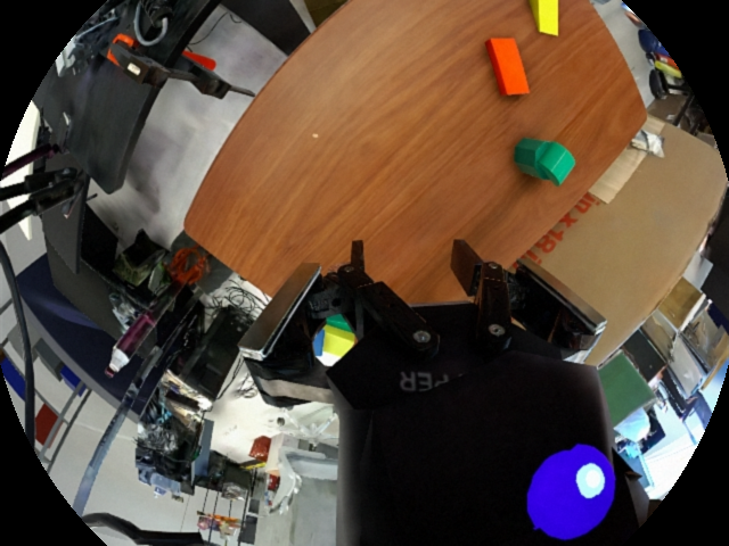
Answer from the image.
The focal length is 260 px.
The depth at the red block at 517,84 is 17.1 cm.
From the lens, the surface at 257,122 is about 20.7 cm away.
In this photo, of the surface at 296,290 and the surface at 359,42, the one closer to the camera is the surface at 296,290.
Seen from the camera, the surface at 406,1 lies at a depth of 14.4 cm.
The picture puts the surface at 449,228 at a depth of 26.6 cm.
